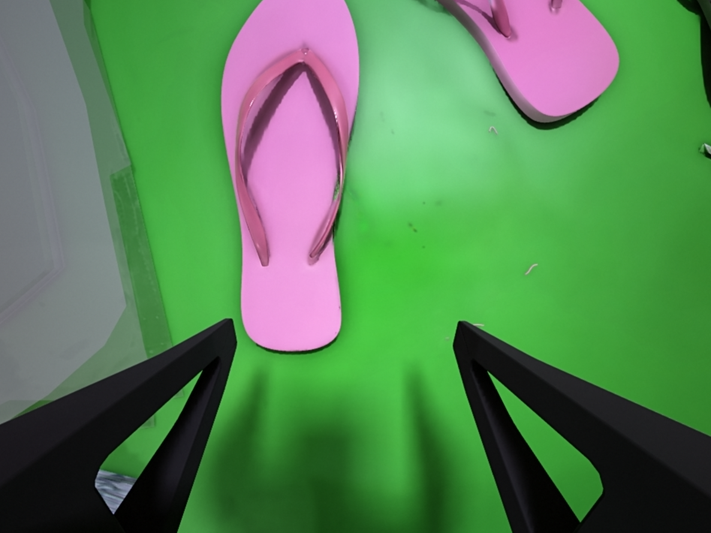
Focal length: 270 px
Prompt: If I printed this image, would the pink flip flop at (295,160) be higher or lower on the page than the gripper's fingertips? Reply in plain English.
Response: In the image, the pink flip flop at (295,160) appears higher than the gripper's fingertips.

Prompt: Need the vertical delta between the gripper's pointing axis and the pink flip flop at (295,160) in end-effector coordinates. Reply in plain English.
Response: Looks like 5.3 cm up.

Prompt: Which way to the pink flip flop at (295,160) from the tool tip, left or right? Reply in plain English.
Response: Left, as far as I can tell.

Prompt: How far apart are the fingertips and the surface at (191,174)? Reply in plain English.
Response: About 17.2 cm.

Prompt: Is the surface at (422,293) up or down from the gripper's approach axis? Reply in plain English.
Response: To aim directly at the surface at (422,293), the end effector must shift, in its own frame, down.

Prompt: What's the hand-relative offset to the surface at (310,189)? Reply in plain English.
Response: Move 2.4 cm to the left, 3.5 cm up and 10.2 cm forward.

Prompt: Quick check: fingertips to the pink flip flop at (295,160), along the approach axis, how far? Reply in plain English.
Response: Around 11.0 cm to go.

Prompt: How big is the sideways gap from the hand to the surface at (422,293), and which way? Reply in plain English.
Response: Estimate: 5.9 cm to the right.

